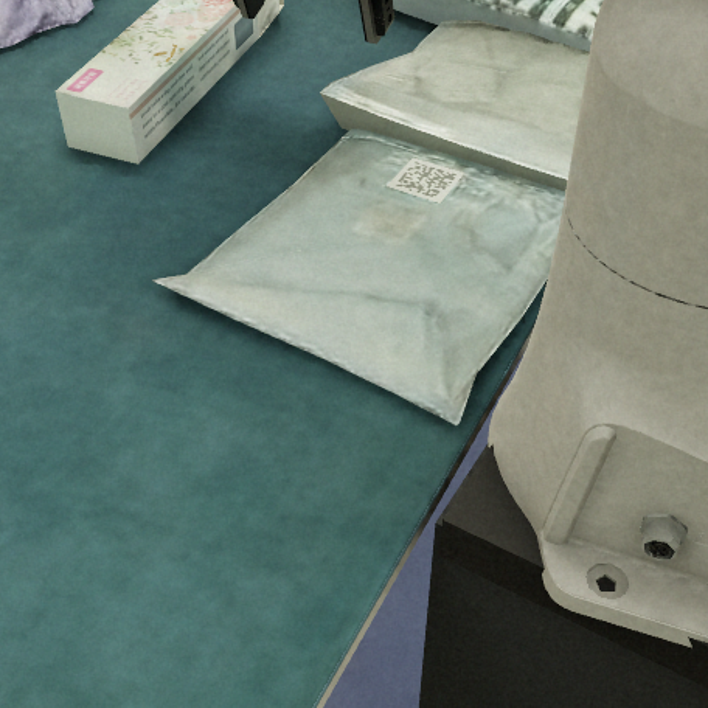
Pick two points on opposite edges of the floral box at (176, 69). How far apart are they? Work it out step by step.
True span ≈ 7.1 cm
Edge pixels: (131, 24), (203, 96)
Span in the image = √((203 − 131)² + (96 − 24)²) = 102 px
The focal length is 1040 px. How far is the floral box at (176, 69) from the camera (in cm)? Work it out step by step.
Depth = focal length × true span / span in the image = 1040 × 7.1 / 102 = 72.4 cm
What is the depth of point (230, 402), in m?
0.541
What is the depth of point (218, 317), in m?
0.588
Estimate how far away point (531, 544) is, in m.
0.442
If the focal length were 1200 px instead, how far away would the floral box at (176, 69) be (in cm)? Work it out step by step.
Depth = focal length × true span / span in the image = 1200 × 7.1 / 102 = 83.5 cm
